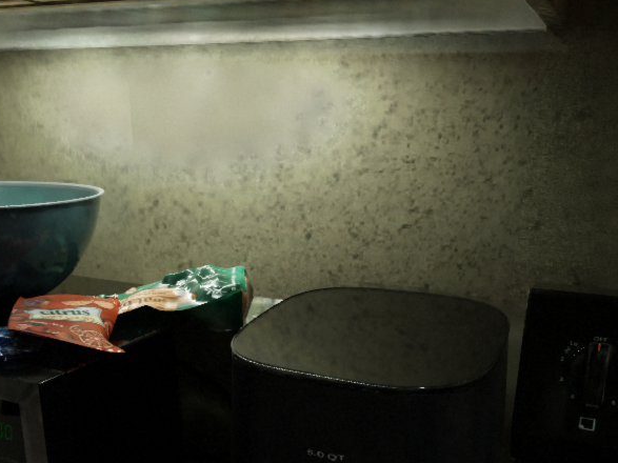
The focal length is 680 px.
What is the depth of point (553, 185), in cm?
72.3
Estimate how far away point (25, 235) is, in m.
0.695
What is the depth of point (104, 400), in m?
0.643
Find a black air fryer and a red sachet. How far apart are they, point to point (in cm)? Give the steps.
Black air fryer: at (424, 373), depth ≈ 57.3 cm
Red sachet: at (70, 323), depth ≈ 64.1 cm
Gap in the image plane ≈ 33.0 cm
Depth gap = 64.1 - 57.3 = 6.8 cm
Straight-line distance = √(gap in the image plane² + depth gap²) = √(33.0² + 6.8²) = 33.7 cm
